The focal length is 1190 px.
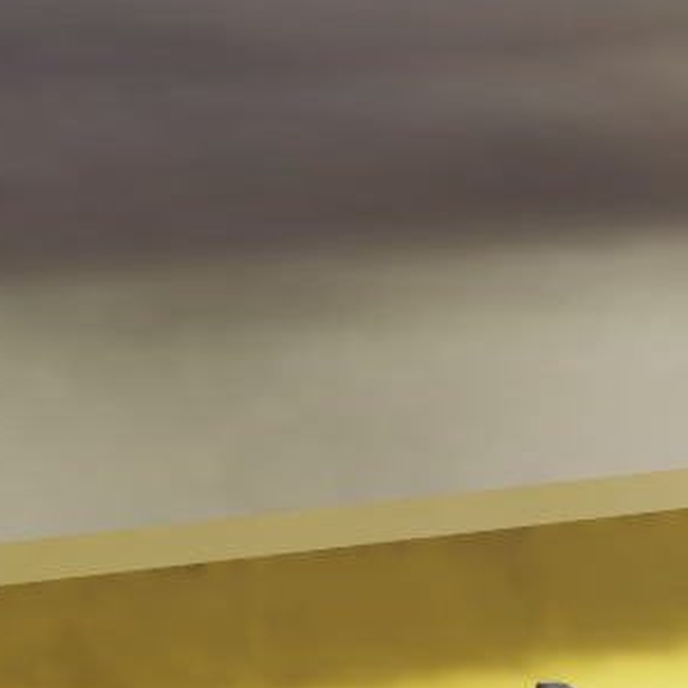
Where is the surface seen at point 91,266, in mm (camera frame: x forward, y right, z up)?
(315, -67, 21)

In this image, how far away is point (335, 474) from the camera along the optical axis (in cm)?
26.4

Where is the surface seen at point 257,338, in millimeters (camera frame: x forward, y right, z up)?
(297, -22, 1)

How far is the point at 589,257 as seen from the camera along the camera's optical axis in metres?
0.33

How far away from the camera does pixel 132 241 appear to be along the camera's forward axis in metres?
0.32

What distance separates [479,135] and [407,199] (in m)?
0.04

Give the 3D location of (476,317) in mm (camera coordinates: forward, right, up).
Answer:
(307, 34, 7)

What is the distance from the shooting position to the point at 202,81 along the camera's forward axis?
391 millimetres

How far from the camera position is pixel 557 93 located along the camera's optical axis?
0.39 metres

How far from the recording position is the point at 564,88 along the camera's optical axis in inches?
15.62

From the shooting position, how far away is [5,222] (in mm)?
328

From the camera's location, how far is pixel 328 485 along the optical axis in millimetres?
261

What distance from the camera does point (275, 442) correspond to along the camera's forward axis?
10.65 inches
